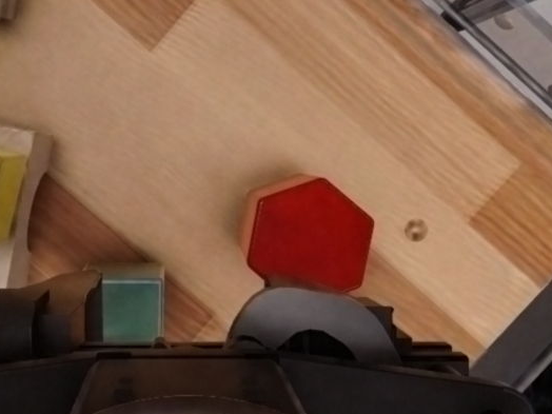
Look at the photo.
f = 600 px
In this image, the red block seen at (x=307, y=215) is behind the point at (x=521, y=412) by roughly 10 centimetres.
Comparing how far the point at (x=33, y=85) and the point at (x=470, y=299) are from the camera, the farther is the point at (x=470, y=299).
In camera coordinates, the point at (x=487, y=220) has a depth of 25 centimetres.
